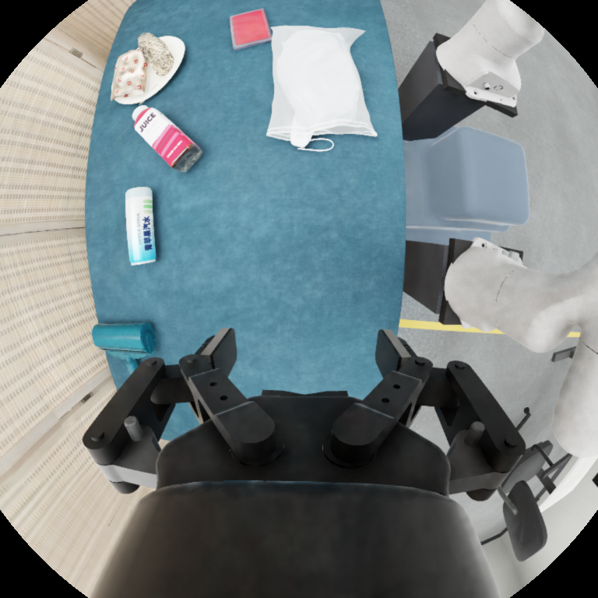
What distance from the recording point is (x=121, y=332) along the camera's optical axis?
0.45 metres

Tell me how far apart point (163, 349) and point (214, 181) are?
375 mm

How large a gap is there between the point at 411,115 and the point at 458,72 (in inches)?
9.05

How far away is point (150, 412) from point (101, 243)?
0.57 m

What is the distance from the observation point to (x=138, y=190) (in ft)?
1.21

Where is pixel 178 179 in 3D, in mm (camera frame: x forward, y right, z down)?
(412, -233, -231)

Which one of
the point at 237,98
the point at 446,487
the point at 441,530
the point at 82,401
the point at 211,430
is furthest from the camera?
the point at 82,401

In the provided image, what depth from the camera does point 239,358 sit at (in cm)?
50.2

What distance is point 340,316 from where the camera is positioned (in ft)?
1.54

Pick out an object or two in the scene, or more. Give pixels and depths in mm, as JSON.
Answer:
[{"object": "beige bag", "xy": [124, 84], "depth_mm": 316}, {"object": "white bag", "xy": [323, 65], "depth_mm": 286}, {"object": "juice bottle", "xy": [180, 147], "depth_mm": 343}, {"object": "drink can", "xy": [142, 206], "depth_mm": 383}, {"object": "teal lint roller", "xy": [120, 344], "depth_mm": 448}, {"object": "red flat box", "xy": [250, 28], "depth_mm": 304}]

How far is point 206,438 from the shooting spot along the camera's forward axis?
0.06 m

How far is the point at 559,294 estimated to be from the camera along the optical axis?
0.567ft

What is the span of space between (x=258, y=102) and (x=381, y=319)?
1.579 ft

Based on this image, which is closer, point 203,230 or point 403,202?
point 403,202

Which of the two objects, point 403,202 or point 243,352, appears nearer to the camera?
point 403,202

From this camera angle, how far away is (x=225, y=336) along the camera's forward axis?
0.428 feet

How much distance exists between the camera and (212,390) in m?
0.07

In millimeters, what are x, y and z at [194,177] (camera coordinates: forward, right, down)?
(410, -198, -231)
